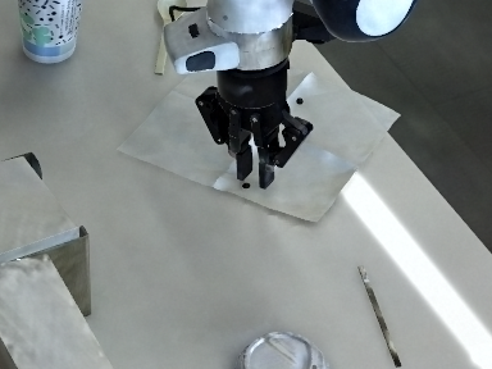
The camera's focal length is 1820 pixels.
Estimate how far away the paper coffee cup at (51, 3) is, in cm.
210.4
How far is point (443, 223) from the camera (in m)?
1.988
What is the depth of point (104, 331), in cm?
183.9
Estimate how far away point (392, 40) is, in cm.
361.0
